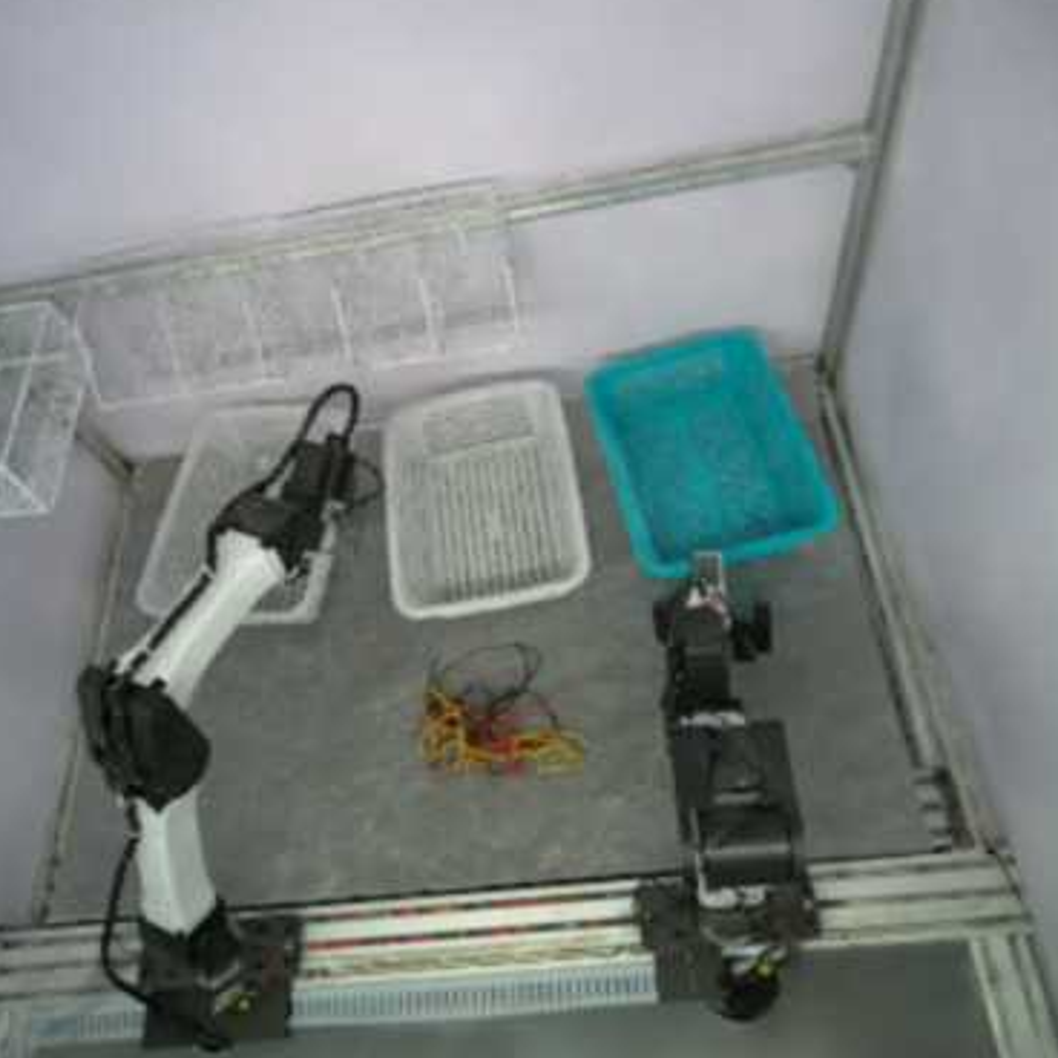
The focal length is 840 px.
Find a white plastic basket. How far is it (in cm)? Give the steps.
Pixel: (409, 426)
Edge pixels: (388, 516), (577, 482)
Size in pixels = √((577 − 388)² + (516 − 482)²) = 192 px
Actual size ≈ 26.7 cm
Distance = focal length × actual size ÷ size in pixels = 840 × 26.7 ÷ 192 = 116.8 cm
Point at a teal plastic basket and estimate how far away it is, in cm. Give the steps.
Pixel: (596, 386)
Edge pixels: (612, 483), (798, 424)
Size in pixels = √((798 − 612)² + (483 − 424)²) = 195 px
Actual size ≈ 26.5 cm
Distance = focal length × actual size ÷ size in pixels = 840 × 26.5 ÷ 195 = 114.2 cm
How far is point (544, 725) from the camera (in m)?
1.112
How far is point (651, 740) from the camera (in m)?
1.081
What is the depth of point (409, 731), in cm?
113.7
